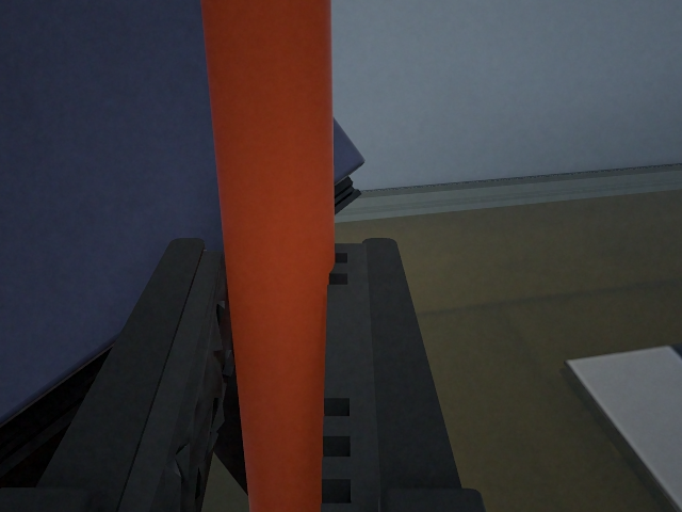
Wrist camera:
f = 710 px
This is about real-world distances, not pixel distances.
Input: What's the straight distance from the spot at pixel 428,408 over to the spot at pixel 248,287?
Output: approx. 0.9 inches
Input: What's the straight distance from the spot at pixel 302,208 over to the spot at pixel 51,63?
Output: approx. 2.5 inches
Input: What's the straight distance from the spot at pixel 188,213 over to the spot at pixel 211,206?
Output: approx. 0.2 inches
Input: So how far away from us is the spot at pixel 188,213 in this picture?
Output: approx. 4.4 inches
